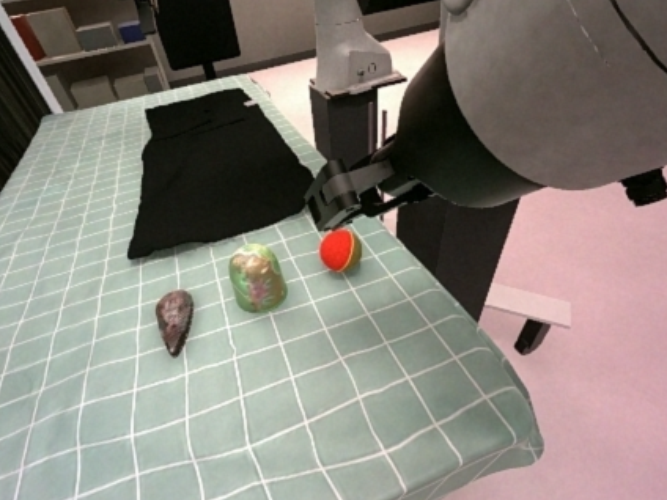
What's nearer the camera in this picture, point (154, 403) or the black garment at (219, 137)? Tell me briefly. Point (154, 403) is the nearer one.
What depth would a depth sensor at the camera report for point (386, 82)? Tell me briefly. Close to 90.7cm.
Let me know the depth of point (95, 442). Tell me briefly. It's about 27.1cm away.
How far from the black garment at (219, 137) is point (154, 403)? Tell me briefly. Roughly 59.0cm in a straight line.
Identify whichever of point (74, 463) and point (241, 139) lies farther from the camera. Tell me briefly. Point (241, 139) is more distant.
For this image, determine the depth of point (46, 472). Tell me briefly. Maybe 25.5cm.
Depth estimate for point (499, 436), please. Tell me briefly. Estimated at 26.6cm.
